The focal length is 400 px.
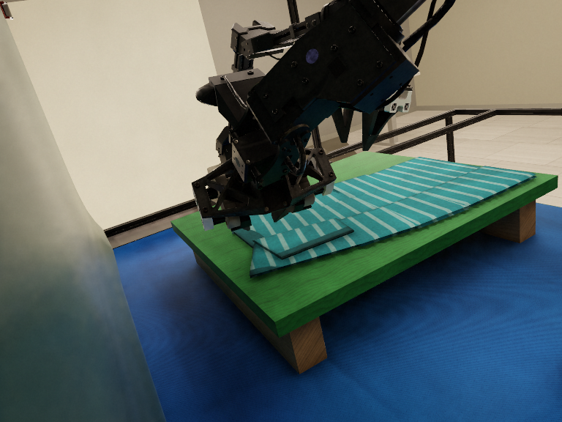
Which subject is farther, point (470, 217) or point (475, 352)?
point (470, 217)

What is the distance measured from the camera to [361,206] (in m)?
0.628

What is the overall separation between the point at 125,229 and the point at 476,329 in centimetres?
90.5

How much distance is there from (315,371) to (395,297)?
0.556ft

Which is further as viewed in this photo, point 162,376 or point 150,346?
point 150,346

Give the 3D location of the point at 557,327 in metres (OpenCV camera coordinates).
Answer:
(0.307, 0.129, 0.445)

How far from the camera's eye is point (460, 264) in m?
0.603

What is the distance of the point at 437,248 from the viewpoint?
500mm

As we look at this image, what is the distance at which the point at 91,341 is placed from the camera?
10.50 inches

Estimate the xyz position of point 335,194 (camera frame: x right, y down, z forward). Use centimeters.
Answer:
(9.7, -2.9, 70.9)

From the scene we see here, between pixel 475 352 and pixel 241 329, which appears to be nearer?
pixel 475 352

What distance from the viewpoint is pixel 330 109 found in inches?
12.17

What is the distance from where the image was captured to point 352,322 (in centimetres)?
52.8

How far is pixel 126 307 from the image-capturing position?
2.097 feet

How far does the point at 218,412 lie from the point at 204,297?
0.253 m

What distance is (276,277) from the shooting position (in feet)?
1.599

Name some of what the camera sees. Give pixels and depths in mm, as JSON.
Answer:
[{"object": "green platform", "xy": [295, 327], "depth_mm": 417}]

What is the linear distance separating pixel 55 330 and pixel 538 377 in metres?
0.420
